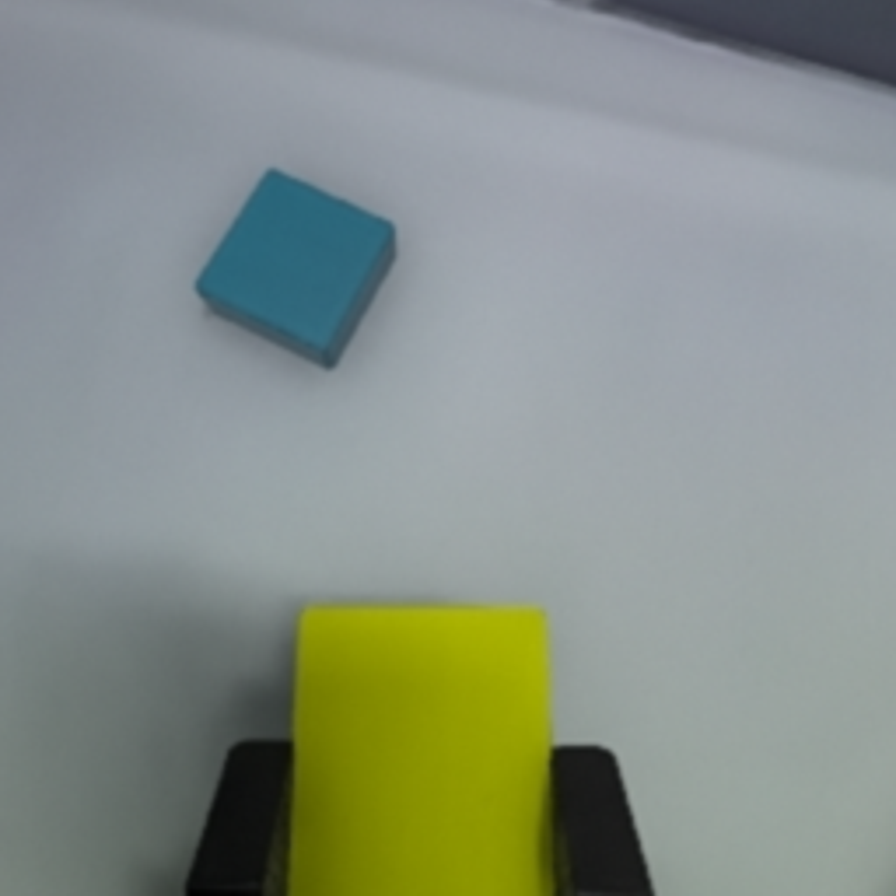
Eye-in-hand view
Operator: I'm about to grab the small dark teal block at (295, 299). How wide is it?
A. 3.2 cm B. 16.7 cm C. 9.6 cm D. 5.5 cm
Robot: A
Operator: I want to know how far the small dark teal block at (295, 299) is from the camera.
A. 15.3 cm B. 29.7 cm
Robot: A
